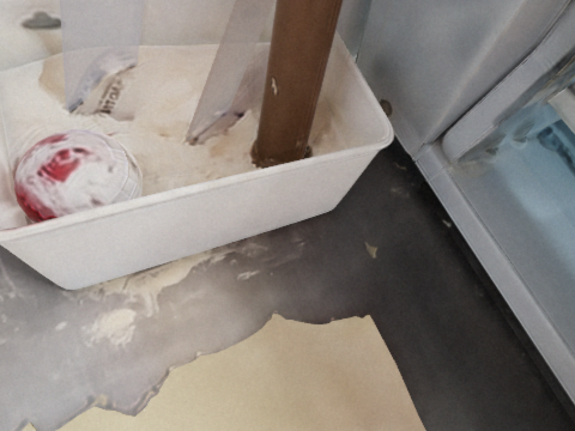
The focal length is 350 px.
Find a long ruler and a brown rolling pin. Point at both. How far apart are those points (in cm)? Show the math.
Long ruler: at (92, 50), depth ≈ 16.3 cm
Brown rolling pin: at (284, 92), depth ≈ 18.0 cm
Difference across the image ≈ 8.9 cm
Depth difference = 18.0 - 16.3 = 1.7 cm
Total distance = √(difference across the image² + depth difference²) = √(8.9² + 1.7²) = 9.1 cm
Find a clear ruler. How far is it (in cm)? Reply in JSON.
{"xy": [206, 111], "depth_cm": 19.2}
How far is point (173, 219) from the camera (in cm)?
16.2
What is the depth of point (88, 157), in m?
0.132
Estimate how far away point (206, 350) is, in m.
0.199
